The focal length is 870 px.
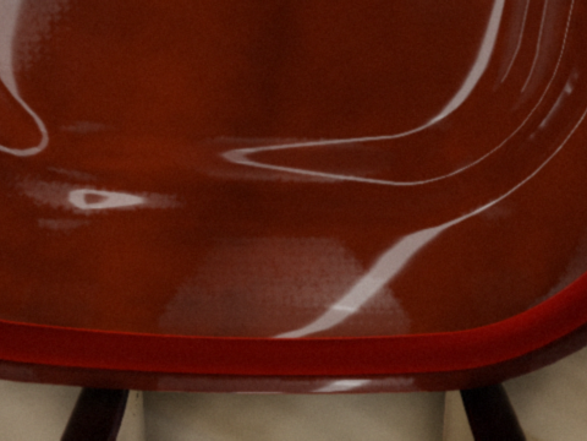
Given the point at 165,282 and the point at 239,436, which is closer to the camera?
the point at 165,282

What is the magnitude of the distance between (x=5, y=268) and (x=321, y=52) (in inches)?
1.79

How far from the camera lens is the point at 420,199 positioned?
0.101m

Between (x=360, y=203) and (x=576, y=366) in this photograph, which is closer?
(x=360, y=203)

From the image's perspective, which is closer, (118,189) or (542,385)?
(118,189)

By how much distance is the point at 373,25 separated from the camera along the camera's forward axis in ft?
0.299

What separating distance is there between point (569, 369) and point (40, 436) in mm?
79

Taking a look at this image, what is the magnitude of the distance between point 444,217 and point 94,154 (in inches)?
1.60

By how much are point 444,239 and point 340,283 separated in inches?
0.53

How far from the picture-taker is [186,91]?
0.308 feet

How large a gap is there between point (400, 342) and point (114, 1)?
5.9 centimetres

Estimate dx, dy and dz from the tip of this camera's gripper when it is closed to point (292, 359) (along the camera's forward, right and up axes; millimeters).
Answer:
(-14, 0, 10)

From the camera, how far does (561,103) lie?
9.6 centimetres

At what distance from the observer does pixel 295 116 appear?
0.313 feet

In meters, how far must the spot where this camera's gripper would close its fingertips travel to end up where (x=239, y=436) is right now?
0.009

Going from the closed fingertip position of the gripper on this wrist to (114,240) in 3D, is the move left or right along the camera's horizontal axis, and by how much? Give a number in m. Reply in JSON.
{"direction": "left", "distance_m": 0.021}

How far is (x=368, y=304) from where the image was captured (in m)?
0.107

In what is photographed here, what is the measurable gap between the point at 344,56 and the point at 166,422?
65mm

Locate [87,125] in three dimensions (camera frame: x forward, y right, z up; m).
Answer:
(0.095, -0.023, 0.010)

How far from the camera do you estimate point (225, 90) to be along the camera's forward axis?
0.308 ft

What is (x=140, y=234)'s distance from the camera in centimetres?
10.2

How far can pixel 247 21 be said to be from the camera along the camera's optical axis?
91 mm

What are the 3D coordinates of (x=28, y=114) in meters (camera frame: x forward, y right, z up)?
(0.095, -0.029, 0.011)

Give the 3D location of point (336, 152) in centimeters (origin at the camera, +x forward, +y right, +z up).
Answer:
(9.8, 0.5, 0.8)
